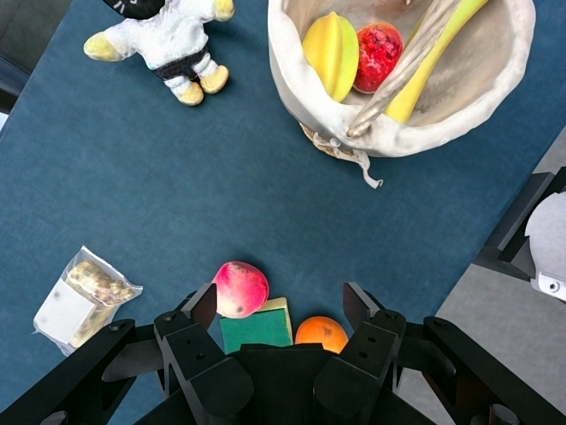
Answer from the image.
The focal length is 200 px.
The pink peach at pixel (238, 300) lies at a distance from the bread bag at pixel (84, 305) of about 222 millimetres.
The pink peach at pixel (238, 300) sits 238 millimetres from the camera.
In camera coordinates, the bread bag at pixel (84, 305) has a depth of 276 millimetres.
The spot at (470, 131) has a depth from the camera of 306 millimetres.
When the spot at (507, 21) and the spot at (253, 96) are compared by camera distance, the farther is the spot at (253, 96).
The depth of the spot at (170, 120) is 303 millimetres.
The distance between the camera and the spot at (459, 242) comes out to 315 millimetres.
